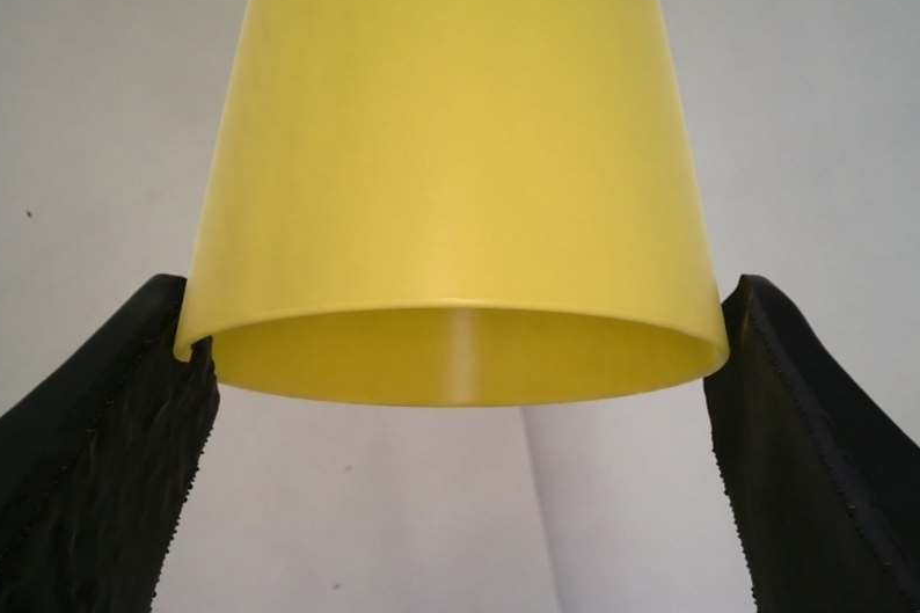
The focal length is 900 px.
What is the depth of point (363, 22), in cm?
10.4
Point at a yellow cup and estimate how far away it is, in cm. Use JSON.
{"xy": [472, 185], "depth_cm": 9.5}
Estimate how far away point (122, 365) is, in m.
0.103
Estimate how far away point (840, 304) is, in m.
0.356
